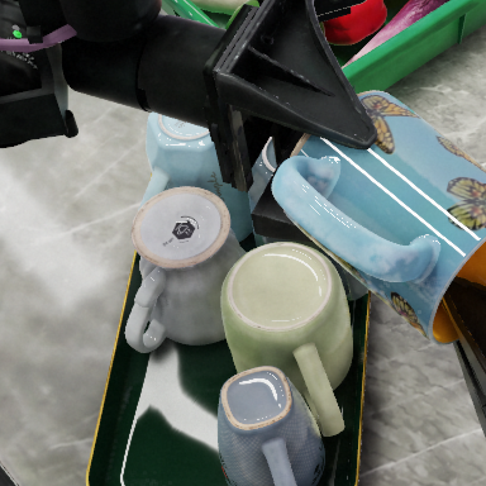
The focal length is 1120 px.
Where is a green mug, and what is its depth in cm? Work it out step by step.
Location: (279, 295)
Edge pixels: (229, 348), (351, 333)
Size in pixels = sqrt((351 - 229)**2 + (348 - 333)**2) = 123 px
Actual size ~ 8.5 cm
Distance = focal length * actual size / size in pixels = 1120 * 8.5 / 123 = 77.4 cm
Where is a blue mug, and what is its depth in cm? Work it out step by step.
Location: (398, 190)
Edge pixels: (354, 277), (460, 149)
Size in pixels = sqrt((460 - 354)**2 + (277 - 149)**2) = 166 px
Actual size ~ 8.3 cm
Distance = focal length * actual size / size in pixels = 1120 * 8.3 / 166 = 56.0 cm
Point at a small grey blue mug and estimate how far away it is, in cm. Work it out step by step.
Location: (255, 456)
Edge pixels: (221, 467), (320, 434)
Size in pixels = sqrt((320 - 221)**2 + (467 - 434)**2) = 104 px
Actual size ~ 6.7 cm
Distance = focal length * actual size / size in pixels = 1120 * 6.7 / 104 = 72.2 cm
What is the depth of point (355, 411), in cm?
78.5
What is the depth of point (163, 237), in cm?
78.4
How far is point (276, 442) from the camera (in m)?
0.69
